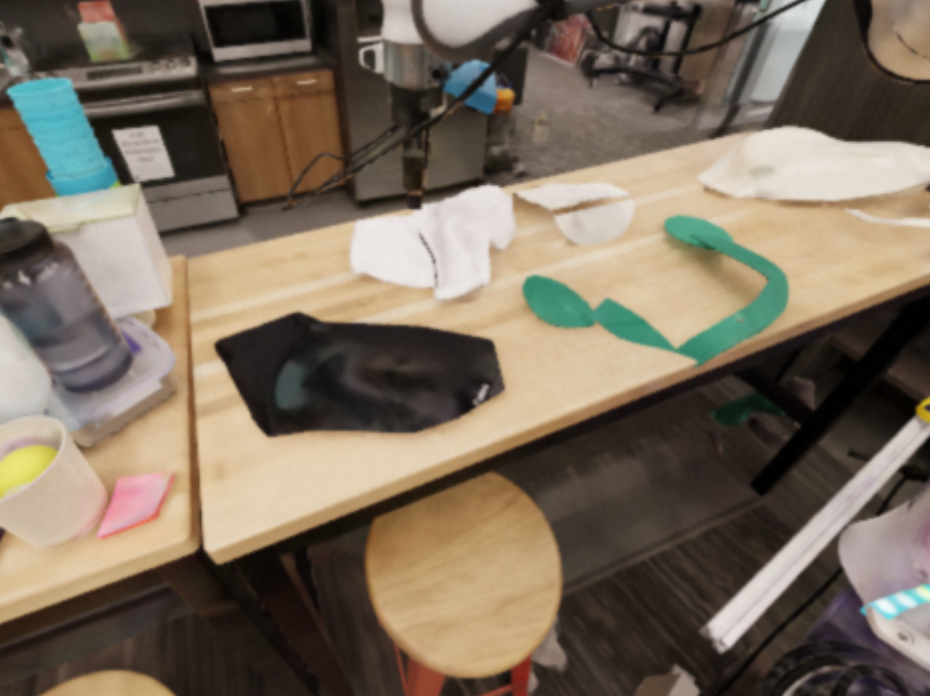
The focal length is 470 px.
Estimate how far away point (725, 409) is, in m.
1.77
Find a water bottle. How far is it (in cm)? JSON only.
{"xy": [70, 344], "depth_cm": 53.6}
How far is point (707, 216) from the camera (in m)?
0.98
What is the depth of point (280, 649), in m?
0.88
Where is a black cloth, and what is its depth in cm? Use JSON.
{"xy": [306, 359], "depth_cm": 68.4}
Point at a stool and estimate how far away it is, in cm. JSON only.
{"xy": [469, 601], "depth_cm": 73.6}
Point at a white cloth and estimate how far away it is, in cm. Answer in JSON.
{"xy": [410, 256], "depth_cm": 88.1}
